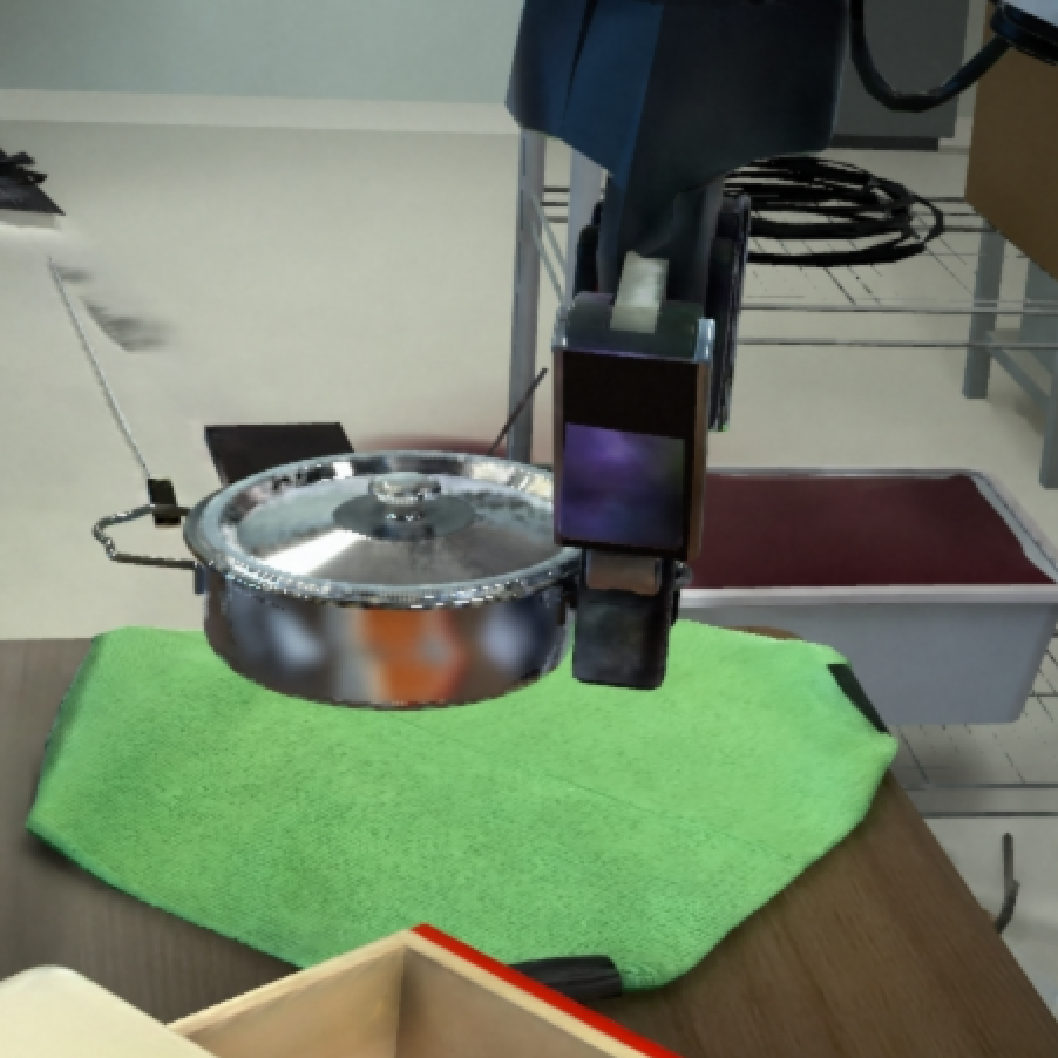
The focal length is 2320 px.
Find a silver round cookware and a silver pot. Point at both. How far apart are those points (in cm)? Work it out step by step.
Silver round cookware: pixel (493, 505), depth ≈ 56.9 cm
Silver pot: pixel (256, 615), depth ≈ 52.8 cm
Gap in the image plane ≈ 5.8 cm
Depth gap = 56.9 - 52.8 = 4.1 cm
Straight-line distance = √(gap in the image plane² + depth gap²) = √(5.8² + 4.1²) = 7.1 cm
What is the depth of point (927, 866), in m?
0.755
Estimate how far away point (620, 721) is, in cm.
83.9
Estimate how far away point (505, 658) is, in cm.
53.3
